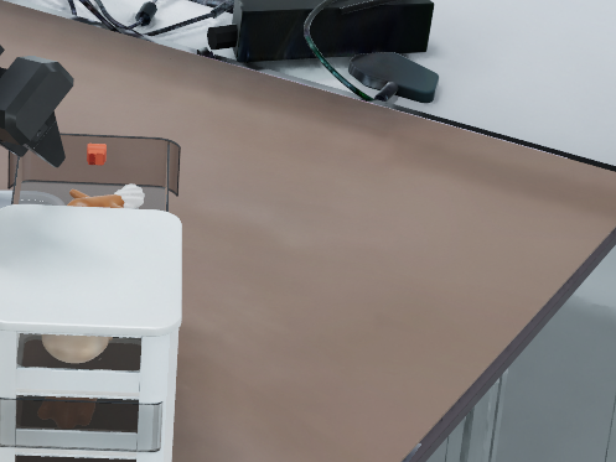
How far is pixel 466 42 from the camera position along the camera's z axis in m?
2.393

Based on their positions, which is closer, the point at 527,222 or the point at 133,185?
the point at 133,185

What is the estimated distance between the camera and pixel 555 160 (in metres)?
2.105

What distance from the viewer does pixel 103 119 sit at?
2139 millimetres

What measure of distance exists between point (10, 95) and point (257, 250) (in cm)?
42.3

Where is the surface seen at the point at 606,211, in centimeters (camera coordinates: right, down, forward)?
(26.9, -1.8, 204.6)

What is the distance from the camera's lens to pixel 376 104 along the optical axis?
2181 mm

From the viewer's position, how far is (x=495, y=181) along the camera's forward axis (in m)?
2.082

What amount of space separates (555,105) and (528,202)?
9.57 inches

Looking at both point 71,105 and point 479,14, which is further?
point 479,14

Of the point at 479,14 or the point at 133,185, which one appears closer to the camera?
the point at 133,185

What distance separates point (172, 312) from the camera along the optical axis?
1.534 m

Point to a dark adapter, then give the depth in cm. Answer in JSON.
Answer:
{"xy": [398, 67], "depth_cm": 229.3}

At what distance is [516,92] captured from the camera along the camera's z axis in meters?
2.291

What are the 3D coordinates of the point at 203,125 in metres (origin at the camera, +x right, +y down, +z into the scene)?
(-0.098, -0.100, 2.144)

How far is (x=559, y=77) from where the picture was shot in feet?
7.649

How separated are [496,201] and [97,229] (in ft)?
1.745

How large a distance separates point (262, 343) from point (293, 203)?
24.4 centimetres
